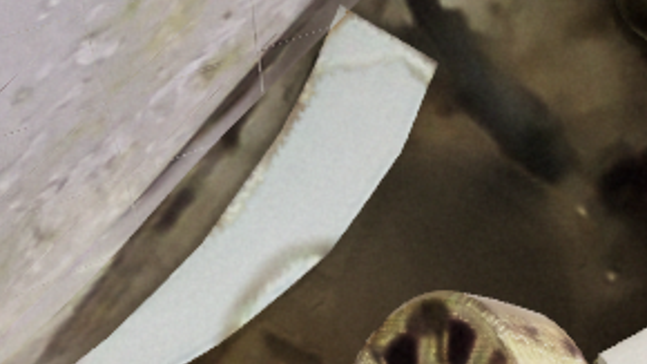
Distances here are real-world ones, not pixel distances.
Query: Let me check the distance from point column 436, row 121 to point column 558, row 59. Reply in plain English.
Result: Best guess: 4.5 centimeters.
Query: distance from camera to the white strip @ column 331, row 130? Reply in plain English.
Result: Estimated at 82.9 centimeters.
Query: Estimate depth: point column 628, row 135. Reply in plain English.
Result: About 83.8 centimeters from the camera.
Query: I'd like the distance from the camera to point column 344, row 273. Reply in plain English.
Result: Point column 344, row 273 sits about 82.3 centimeters away.
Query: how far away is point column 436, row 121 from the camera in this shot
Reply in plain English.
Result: 84.2 centimeters from the camera.
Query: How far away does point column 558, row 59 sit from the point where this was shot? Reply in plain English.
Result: 84.8 centimeters or so.
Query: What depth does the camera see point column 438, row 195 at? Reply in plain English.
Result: Its depth is about 83.2 centimeters.
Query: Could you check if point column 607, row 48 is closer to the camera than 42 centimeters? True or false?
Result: false
